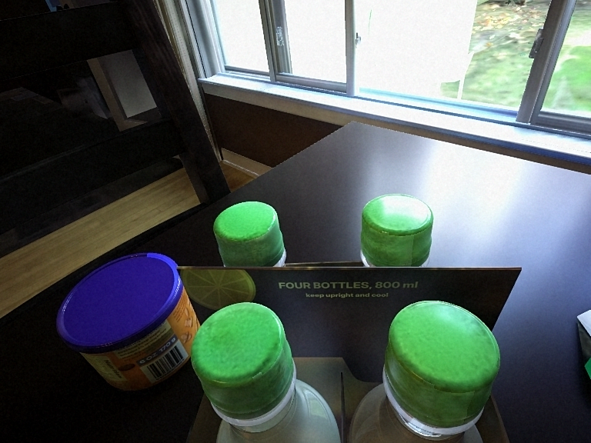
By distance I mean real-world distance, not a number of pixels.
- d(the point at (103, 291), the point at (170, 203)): 67.8 inches
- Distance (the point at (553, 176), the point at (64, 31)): 22.2 inches
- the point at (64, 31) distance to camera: 13.6 inches
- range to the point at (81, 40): 14.0 inches
